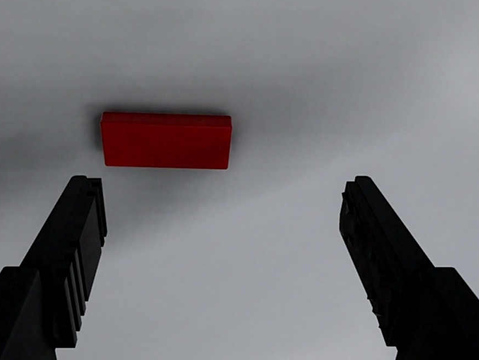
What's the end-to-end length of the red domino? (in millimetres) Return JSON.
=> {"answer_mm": 43}
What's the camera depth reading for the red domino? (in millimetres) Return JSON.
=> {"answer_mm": 164}
